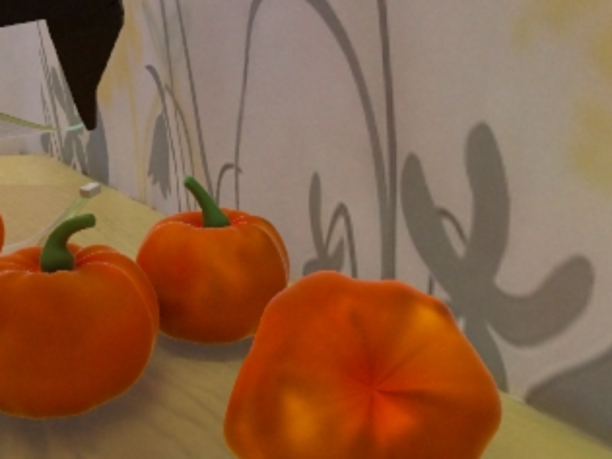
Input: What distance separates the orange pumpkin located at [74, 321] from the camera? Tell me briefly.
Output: Roughly 24.8 cm.
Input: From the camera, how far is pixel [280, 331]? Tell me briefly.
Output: Roughly 19.3 cm.
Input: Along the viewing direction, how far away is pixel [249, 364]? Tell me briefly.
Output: Roughly 19.6 cm from the viewpoint.
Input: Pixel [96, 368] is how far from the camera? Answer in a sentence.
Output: I'd estimate 25.3 cm.
